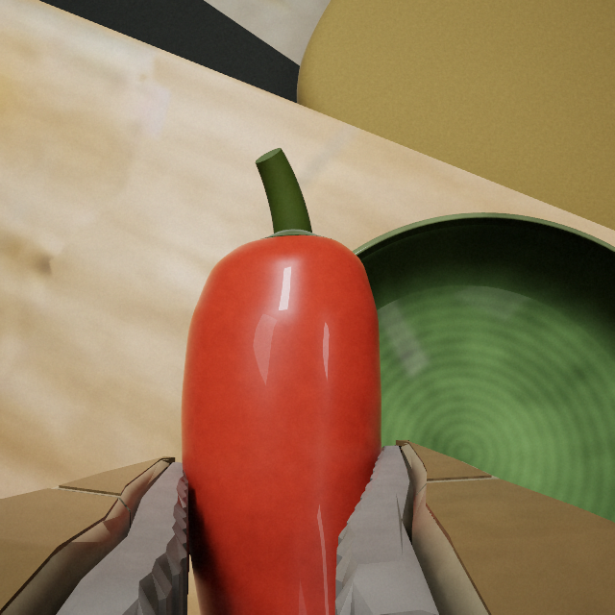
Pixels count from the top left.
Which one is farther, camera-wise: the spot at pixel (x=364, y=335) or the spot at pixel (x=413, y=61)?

the spot at pixel (x=413, y=61)

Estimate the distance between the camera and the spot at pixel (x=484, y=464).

255 millimetres

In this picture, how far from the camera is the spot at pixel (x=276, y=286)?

117 millimetres

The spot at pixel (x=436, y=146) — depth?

702 millimetres

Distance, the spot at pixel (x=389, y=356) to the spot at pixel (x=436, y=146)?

510 millimetres

